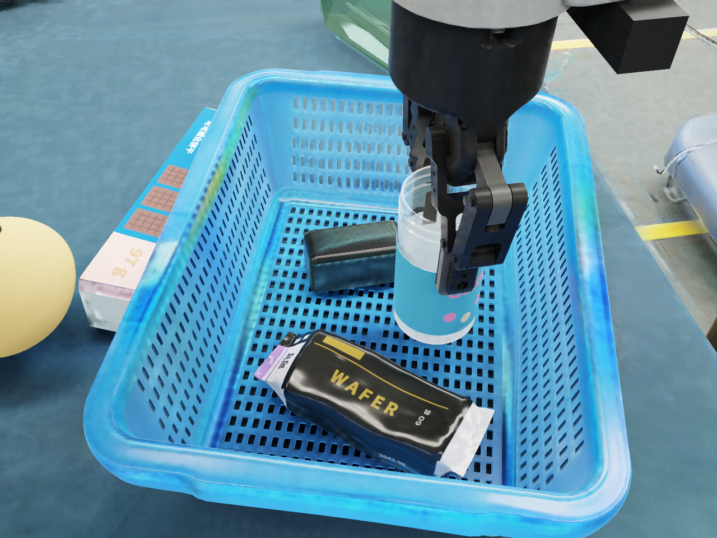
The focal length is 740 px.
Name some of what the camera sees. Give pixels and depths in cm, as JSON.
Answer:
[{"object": "blue basket", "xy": [201, 464], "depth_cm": 33.6}, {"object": "dark block", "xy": [339, 269], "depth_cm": 52.4}, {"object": "snack bar", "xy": [411, 433], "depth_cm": 41.9}]

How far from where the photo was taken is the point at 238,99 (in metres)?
0.54

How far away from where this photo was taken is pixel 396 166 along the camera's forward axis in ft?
2.15

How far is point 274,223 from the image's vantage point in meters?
0.59

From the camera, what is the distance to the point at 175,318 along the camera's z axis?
42.2cm

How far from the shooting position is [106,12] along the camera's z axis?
0.83m

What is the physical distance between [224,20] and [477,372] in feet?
1.74

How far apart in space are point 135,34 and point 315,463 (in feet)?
2.04

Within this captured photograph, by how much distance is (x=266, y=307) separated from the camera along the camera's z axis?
538 millimetres

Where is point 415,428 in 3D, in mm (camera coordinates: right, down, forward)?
(33, 92, 421)

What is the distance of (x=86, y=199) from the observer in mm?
616

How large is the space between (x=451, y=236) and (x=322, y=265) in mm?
154

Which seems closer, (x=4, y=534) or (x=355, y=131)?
(x=4, y=534)

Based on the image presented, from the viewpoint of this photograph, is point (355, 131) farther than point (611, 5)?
Yes

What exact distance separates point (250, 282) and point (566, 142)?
0.25 m

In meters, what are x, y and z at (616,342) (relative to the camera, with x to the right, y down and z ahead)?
(0.183, 0.052, 0.522)

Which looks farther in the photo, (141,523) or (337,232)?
(337,232)

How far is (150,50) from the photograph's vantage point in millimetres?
781
